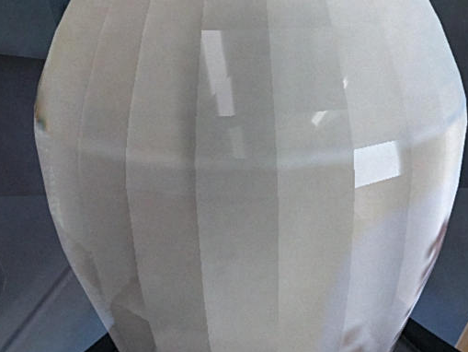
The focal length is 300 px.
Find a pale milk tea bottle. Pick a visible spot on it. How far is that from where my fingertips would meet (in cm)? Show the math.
Where the fingertips would meet: at (255, 312), depth ≈ 9.0 cm
Pale milk tea bottle: at (211, 86), depth ≈ 2.3 cm
Forward = object depth − fingertip depth = 2.3 − 9.0 = -6.7 cm
Right of the fingertips ≈ -0.4 cm
Down from the fingertips ≈ -5.3 cm
Straight-line distance = √(forward² + right² + down²) = √((-6.7)² + (-0.4)² + (-5.3)²) = 8.6 cm
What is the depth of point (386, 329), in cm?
3.5
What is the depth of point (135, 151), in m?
0.025
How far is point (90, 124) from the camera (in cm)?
2.7
